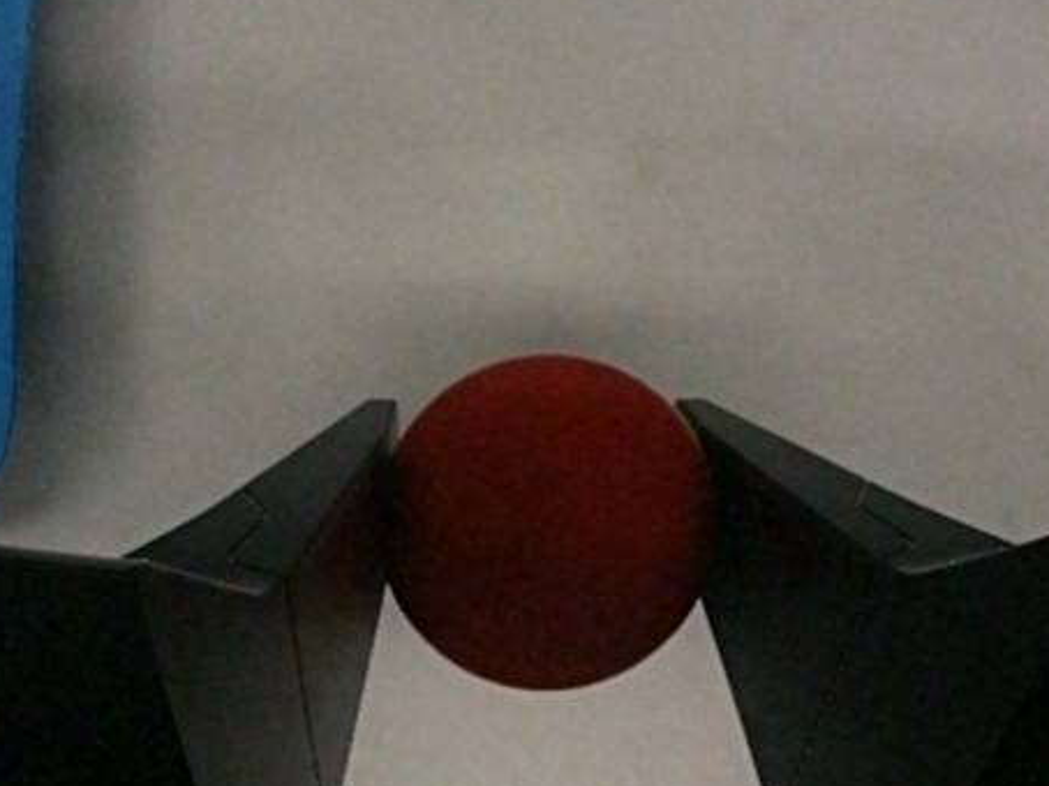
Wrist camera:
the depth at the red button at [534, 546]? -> 8.5 cm
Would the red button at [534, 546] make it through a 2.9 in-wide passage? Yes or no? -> yes
